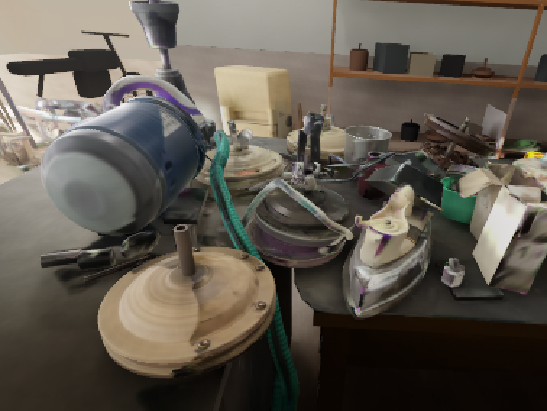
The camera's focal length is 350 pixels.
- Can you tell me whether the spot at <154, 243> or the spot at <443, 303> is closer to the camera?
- the spot at <443, 303>
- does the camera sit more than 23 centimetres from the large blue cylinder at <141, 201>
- yep
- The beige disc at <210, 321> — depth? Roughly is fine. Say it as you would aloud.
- thirty-six centimetres
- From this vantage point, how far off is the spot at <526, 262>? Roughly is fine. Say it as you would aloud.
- forty-three centimetres
